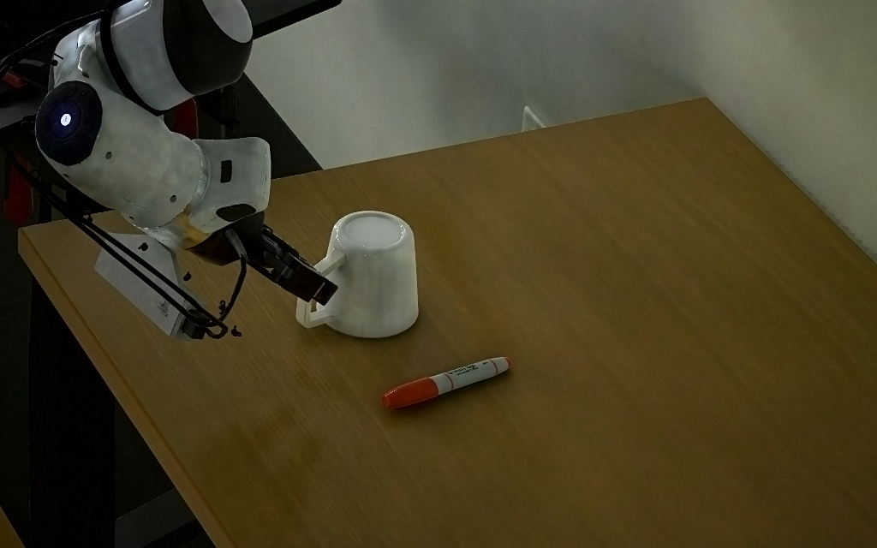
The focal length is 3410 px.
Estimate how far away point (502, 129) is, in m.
4.062
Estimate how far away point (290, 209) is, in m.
3.331
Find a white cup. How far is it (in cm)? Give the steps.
Position in the image: (381, 273)
Edge pixels: (352, 336), (375, 211)
Apparent span = √((375 - 352)² + (336 - 211)²) = 127 px
Actual span ≈ 11.9 cm
Distance from the camera = focal length · actual span / apparent span = 3410 · 11.9 / 127 = 319.5 cm
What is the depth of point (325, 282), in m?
3.053
